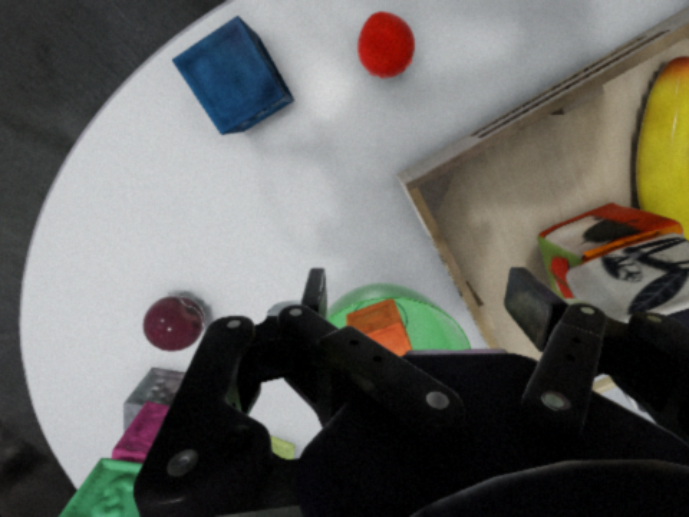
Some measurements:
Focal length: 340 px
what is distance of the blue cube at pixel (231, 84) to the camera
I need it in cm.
24.1 centimeters
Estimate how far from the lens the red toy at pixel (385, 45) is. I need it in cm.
23.5 centimeters
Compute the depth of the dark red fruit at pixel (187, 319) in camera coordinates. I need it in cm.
32.8 centimeters
